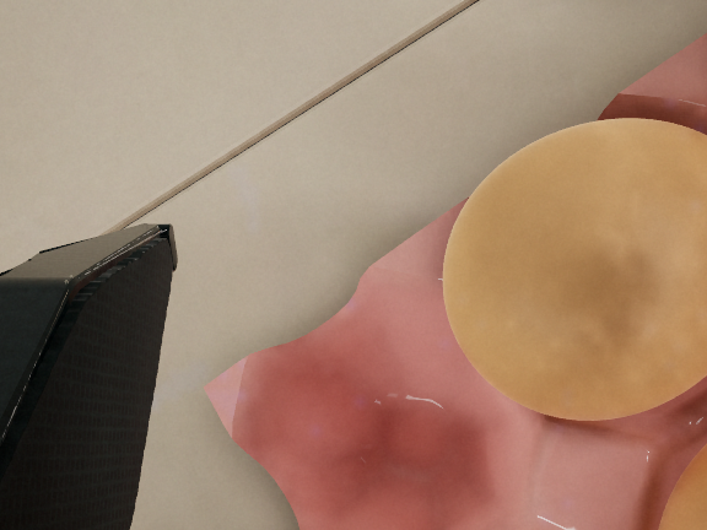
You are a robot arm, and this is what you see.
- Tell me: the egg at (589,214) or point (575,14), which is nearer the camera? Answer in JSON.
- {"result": "egg at (589,214)"}
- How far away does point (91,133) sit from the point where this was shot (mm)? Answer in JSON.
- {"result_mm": 225}
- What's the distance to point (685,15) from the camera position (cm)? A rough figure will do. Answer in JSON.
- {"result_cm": 19}
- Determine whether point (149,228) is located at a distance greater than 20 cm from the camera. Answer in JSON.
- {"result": false}
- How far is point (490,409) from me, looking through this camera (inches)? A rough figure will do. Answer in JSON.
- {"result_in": 7}
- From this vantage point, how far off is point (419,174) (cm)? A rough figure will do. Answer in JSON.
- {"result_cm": 20}
